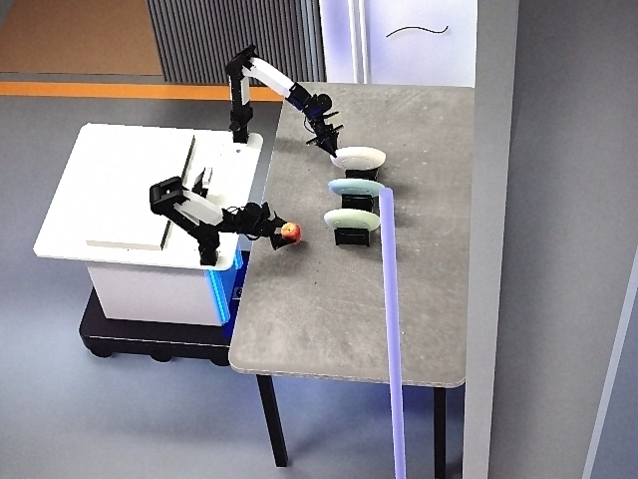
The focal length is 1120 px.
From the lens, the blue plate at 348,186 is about 3.84 m away.
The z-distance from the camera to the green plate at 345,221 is 3.76 m.
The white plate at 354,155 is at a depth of 3.89 m.
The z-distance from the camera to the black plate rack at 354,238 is 3.85 m.
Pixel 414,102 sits 4.32 m from the camera.
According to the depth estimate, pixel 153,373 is 4.50 m from the camera.
